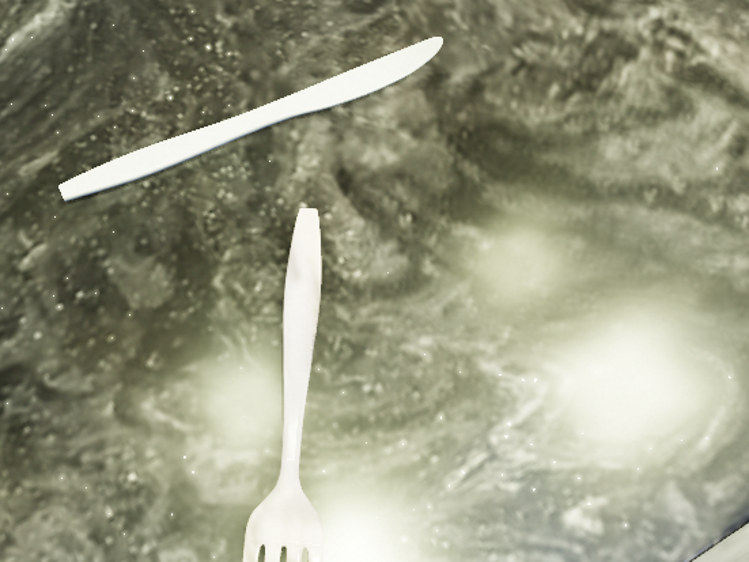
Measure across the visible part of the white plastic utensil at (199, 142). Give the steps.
Physical size ≈ 18.3 cm
Endpoints: (62, 195), (437, 51)
Apparent size = √((437 - 62)² + (195 - 51)²) = 402 px
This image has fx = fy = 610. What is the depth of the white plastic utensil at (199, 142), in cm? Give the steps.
Depth = focal length × physical size / apparent size = 610 × 18.3 / 402 = 27.8 cm
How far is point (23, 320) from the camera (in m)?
0.24
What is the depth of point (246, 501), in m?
0.22
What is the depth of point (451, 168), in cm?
26.6
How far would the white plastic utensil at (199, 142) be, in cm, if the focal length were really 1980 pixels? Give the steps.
Depth = focal length × physical size / apparent size = 1980 × 18.3 / 402 = 90.1 cm
